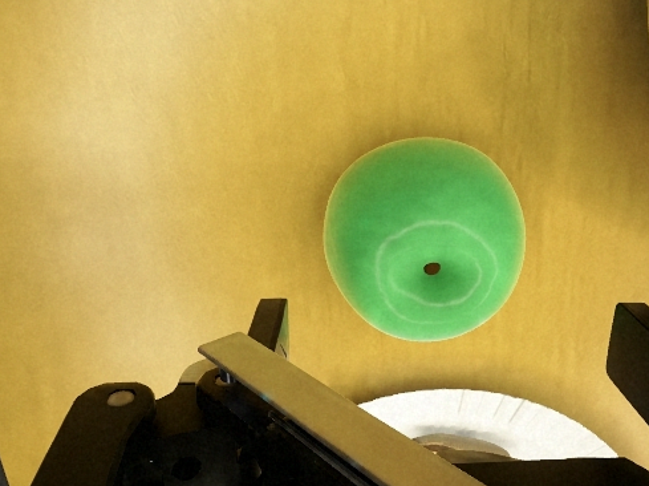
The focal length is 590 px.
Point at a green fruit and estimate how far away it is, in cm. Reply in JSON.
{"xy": [434, 222], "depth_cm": 19.5}
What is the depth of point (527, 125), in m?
0.256
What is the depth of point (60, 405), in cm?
29.9
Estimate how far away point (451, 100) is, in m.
0.253
